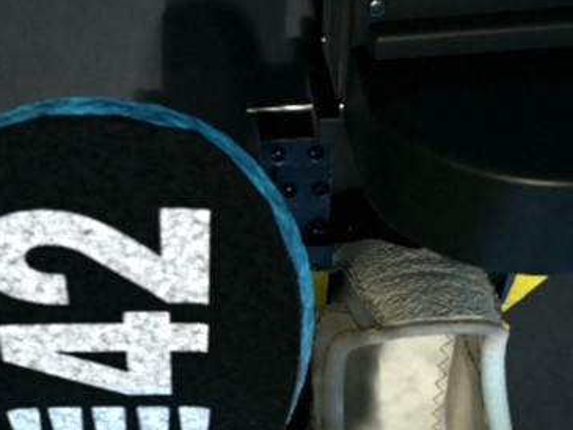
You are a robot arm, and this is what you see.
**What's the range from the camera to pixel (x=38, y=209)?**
76mm

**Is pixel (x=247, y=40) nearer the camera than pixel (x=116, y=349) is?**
no

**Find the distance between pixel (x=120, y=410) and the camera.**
100mm

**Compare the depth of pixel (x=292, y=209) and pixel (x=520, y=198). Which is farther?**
pixel (x=292, y=209)

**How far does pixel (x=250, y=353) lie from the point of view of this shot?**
92mm

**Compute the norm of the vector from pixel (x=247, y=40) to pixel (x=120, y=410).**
257mm

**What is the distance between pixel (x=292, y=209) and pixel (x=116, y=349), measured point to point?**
168mm

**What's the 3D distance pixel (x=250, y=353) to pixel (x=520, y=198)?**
81mm

